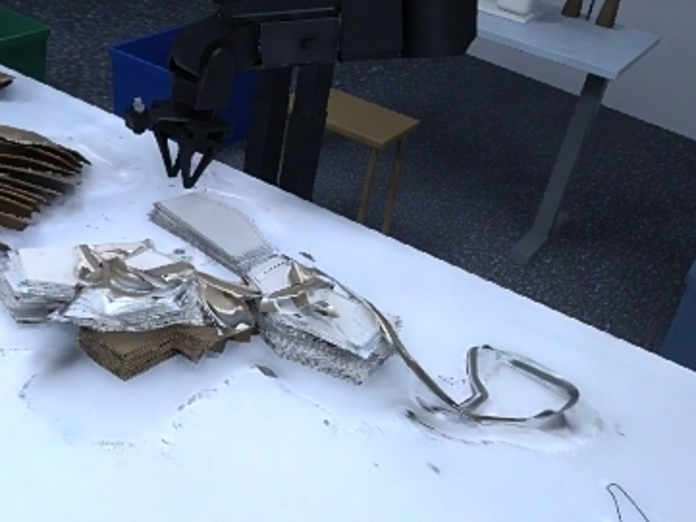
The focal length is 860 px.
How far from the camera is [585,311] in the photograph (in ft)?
9.408

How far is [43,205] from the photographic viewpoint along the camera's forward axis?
1144mm

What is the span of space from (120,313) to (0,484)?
20.4cm

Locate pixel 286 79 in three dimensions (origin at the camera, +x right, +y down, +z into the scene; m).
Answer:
(-0.130, -0.373, 1.788)

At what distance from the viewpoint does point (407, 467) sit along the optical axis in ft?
2.804

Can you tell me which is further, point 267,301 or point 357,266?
point 357,266

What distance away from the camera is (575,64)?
2.669 m

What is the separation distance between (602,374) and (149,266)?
1.808 feet

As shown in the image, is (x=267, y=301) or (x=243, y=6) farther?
(x=243, y=6)

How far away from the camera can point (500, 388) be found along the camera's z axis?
993mm

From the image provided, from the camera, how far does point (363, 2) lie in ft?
3.600

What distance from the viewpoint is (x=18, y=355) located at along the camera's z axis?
88.0 centimetres

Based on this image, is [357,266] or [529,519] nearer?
[529,519]

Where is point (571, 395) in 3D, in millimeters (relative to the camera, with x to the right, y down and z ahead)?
(253, 154, 1000)

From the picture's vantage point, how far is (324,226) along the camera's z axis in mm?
1236

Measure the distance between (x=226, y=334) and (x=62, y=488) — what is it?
0.254 metres

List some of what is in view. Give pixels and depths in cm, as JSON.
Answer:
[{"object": "long looped strap", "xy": [554, 382], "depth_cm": 101.2}]

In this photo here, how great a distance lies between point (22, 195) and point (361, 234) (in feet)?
1.534
